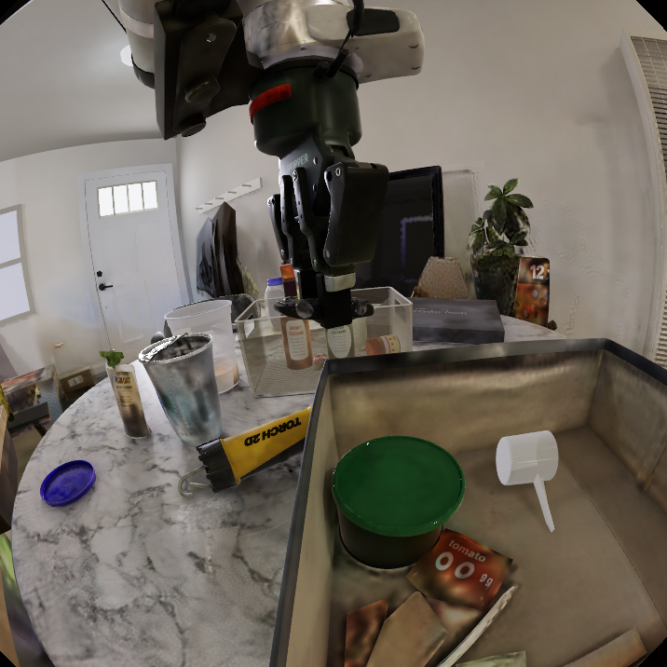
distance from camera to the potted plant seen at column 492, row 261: 83.8cm
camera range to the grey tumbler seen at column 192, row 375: 31.9cm
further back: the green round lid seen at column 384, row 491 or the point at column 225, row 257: the point at column 225, row 257
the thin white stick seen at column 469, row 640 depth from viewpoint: 10.9cm
